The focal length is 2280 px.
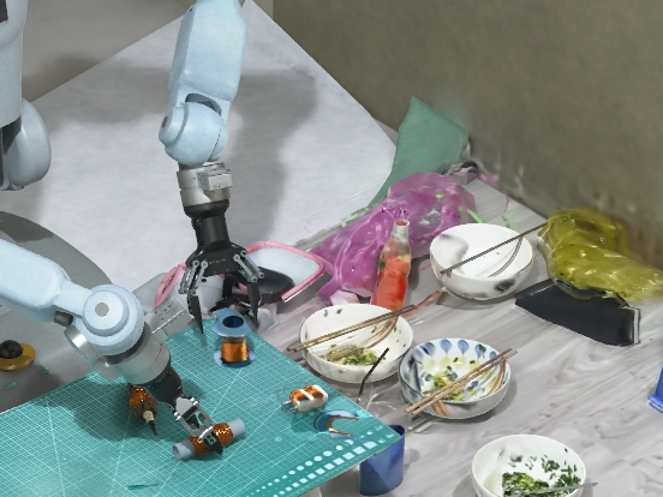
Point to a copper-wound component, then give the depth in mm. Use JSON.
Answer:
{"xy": [312, 399], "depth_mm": 3364}

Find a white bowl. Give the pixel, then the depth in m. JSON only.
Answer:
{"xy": [544, 453], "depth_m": 3.719}

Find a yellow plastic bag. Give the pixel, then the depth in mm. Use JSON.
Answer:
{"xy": [569, 235], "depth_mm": 4224}

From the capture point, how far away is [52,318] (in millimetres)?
3092

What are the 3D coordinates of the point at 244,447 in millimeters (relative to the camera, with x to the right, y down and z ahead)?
(-126, 288, 3295)

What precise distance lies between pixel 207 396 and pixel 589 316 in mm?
976

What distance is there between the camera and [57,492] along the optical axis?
10.496ft

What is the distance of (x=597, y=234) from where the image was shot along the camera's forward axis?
4244mm

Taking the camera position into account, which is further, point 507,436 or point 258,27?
point 258,27

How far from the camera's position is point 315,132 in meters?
4.68

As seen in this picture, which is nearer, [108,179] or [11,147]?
[11,147]

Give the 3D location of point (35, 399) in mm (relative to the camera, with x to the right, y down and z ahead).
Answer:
(-441, 224, 3389)

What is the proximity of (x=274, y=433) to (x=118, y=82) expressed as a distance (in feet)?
5.58

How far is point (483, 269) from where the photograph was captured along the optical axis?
4.25 meters

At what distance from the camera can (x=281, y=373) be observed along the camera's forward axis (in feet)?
11.33

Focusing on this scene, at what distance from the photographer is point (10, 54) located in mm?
3318

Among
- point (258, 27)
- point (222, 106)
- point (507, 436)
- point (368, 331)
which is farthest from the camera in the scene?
point (258, 27)

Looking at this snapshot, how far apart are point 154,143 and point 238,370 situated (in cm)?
126.3

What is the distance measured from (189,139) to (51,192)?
3.685 ft

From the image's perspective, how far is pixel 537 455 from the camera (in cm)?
372.4
